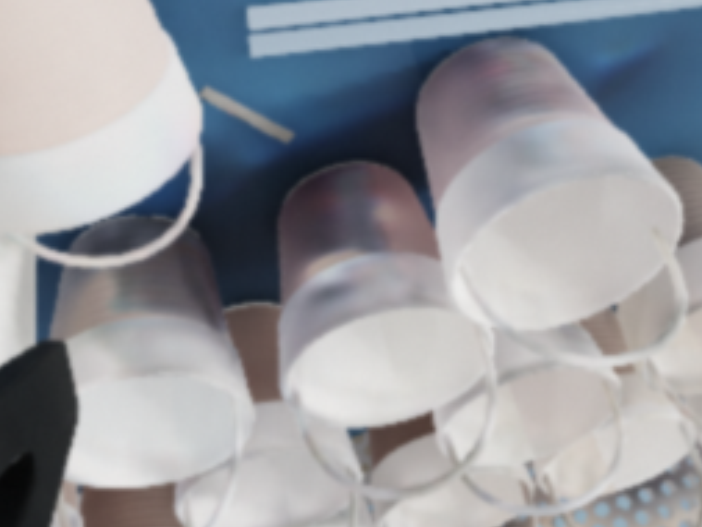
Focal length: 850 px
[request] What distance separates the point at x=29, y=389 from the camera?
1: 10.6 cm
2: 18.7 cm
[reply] 1: 10.6 cm
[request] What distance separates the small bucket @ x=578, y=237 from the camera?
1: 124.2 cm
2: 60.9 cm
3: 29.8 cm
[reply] 3: 29.8 cm
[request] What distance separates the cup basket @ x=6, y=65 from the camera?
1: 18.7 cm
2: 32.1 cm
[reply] 1: 18.7 cm
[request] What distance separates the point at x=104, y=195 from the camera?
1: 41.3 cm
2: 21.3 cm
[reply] 2: 21.3 cm
